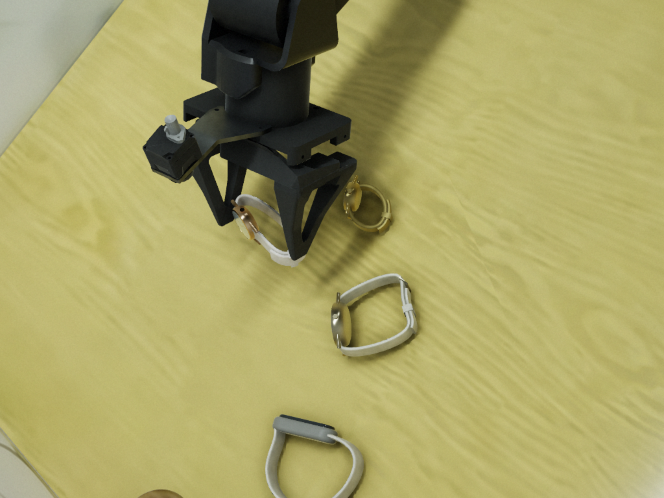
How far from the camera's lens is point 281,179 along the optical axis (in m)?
0.800

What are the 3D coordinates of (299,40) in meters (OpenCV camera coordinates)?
(-0.021, -0.132, 0.770)

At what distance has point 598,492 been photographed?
0.779 m

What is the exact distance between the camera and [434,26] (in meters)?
0.946

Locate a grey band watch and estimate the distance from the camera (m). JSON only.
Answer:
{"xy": [288, 424], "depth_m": 0.860}

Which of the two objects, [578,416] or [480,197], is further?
[480,197]

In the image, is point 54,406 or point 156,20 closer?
point 54,406

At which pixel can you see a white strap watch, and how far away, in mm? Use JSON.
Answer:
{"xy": [340, 307], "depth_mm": 863}

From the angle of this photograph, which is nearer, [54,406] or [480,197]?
[480,197]

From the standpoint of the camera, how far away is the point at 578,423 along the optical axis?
0.798 meters

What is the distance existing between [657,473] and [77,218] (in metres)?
0.518

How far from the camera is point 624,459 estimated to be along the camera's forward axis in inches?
30.67

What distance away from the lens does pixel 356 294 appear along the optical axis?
0.882 metres

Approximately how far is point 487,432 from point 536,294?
0.101 meters

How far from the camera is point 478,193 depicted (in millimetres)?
883

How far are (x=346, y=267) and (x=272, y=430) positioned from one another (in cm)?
13.2

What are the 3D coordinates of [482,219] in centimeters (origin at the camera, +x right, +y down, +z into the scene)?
(10.8, -2.1, 87.5)

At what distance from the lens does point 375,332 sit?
879 millimetres

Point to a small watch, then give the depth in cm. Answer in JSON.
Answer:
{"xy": [353, 191], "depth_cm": 90.1}

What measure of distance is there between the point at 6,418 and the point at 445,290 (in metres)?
0.378

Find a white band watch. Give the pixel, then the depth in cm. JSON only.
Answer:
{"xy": [247, 225], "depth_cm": 87.5}
